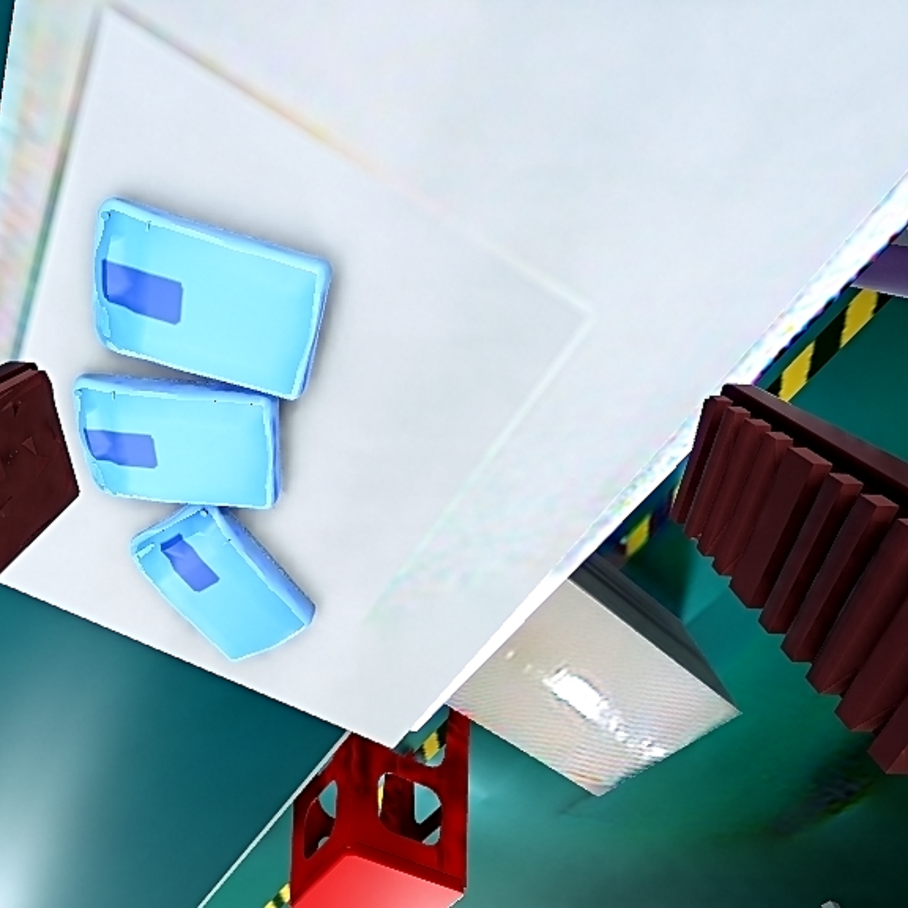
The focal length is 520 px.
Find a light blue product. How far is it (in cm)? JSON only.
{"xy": [193, 319], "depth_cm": 22.3}
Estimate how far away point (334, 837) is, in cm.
104.1
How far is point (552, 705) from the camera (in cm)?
107.1
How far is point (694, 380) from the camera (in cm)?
24.4
